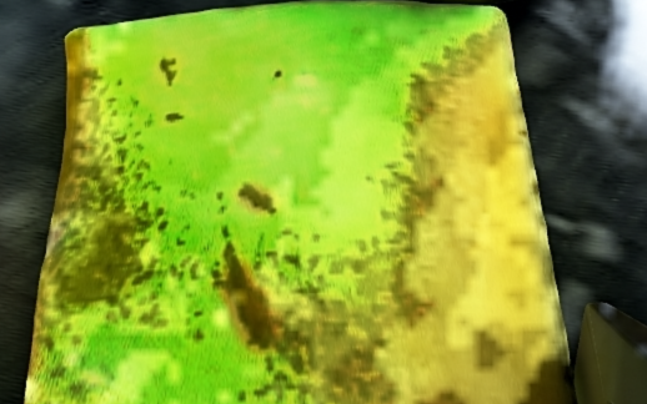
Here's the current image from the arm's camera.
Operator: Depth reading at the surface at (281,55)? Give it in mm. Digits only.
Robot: 152
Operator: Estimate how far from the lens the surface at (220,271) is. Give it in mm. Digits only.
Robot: 131
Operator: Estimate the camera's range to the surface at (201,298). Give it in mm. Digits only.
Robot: 129
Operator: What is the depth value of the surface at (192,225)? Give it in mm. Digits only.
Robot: 137
